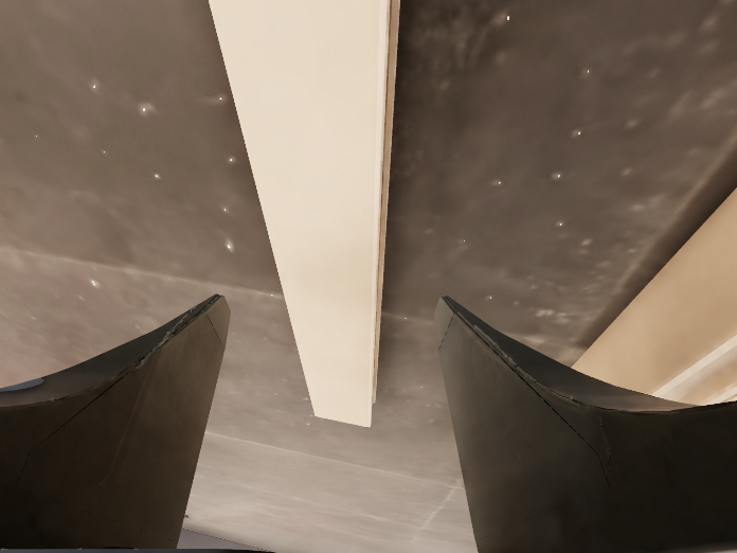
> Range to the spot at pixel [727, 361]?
About 13.5 centimeters
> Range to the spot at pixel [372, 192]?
About 12.0 centimeters
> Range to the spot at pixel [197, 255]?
About 19.7 centimeters
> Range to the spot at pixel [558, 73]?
About 10.6 centimeters
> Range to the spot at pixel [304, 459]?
About 47.1 centimeters
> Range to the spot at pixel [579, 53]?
About 10.2 centimeters
